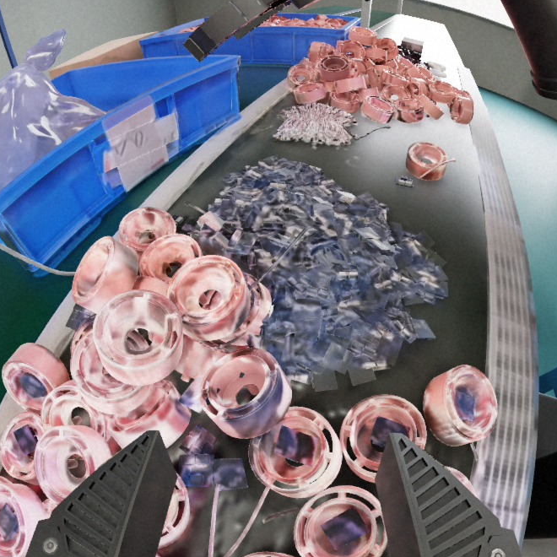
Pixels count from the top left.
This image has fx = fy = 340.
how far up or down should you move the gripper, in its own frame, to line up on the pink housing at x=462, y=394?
5.9 cm down
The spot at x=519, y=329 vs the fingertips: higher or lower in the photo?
higher
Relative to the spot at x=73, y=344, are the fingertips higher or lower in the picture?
lower
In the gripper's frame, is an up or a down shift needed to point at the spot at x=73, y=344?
down
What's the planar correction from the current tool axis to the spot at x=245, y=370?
2.5 cm left / 4.9 cm down
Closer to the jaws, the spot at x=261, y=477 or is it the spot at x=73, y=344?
the spot at x=261, y=477
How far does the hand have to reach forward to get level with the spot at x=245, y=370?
10.1 cm
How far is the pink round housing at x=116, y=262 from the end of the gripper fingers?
16.8 cm
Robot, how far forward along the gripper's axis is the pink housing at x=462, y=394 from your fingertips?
8.3 cm
